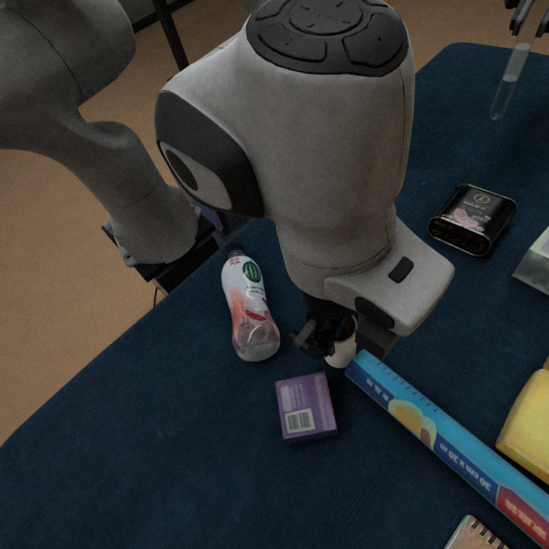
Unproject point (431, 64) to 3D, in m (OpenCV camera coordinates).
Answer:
(0.415, -0.553, 0.860)

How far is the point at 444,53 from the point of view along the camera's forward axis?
0.878 metres

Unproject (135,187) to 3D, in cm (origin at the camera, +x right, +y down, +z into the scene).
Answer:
(-21.6, -13.5, 50.9)

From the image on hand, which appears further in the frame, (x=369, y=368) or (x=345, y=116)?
(x=369, y=368)

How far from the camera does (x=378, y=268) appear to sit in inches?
9.03

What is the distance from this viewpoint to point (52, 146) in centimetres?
40.7

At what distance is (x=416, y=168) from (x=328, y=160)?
0.595 metres

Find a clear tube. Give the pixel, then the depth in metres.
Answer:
(504, 96), 0.479 metres

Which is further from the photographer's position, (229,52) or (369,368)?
(369,368)

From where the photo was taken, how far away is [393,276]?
0.226 metres

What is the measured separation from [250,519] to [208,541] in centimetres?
5.4

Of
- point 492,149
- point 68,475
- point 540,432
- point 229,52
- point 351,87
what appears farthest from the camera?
point 492,149

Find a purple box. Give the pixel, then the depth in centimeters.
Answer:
[294,398], 41.5 centimeters

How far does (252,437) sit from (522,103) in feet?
2.850

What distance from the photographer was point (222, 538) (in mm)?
385

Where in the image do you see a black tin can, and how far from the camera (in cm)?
[486, 220], 50.5 cm

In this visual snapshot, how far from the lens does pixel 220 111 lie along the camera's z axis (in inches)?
7.04

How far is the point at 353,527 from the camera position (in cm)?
36.9

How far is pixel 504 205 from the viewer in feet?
1.687

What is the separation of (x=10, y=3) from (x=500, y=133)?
0.817 m
